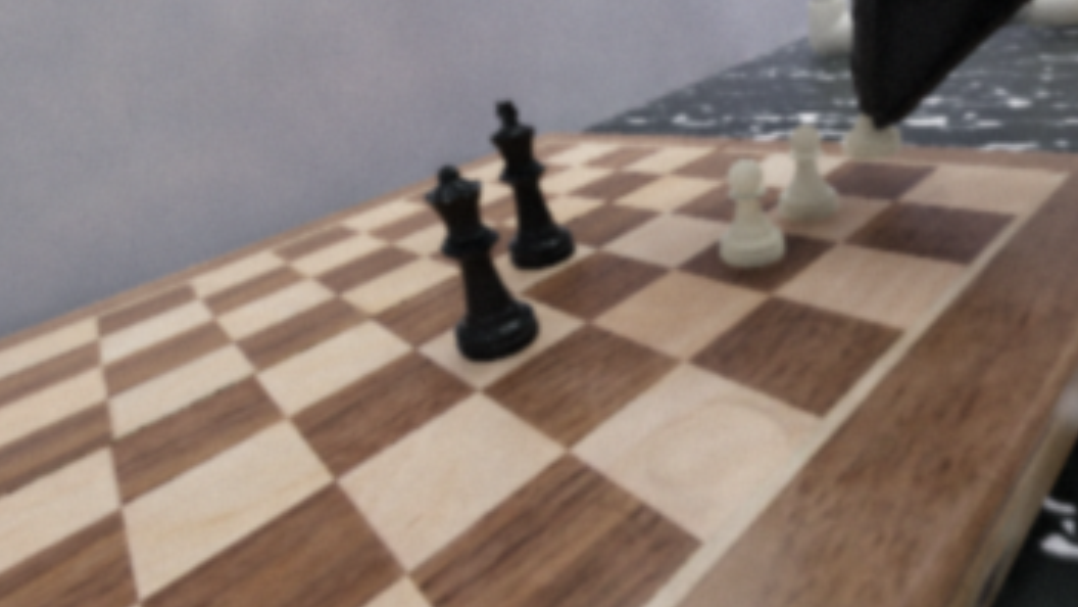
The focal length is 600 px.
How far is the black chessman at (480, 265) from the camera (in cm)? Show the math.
Actual span ≈ 4.2 cm
Edges: (455, 166), (503, 357)
Span in the image = √((503 - 455)² + (357 - 166)²) = 197 px
Distance from the camera = focal length × actual span / span in the image = 600 × 4.2 / 197 = 12.8 cm
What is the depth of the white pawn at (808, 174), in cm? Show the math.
Actual span ≈ 2.5 cm
Edges: (808, 125), (808, 220)
Span in the image = 220 - 125 = 95 px
Distance from the camera = focal length × actual span / span in the image = 600 × 2.5 / 95 = 15.8 cm
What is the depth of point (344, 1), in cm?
35.1
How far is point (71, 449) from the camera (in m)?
0.132
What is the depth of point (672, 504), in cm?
8.7
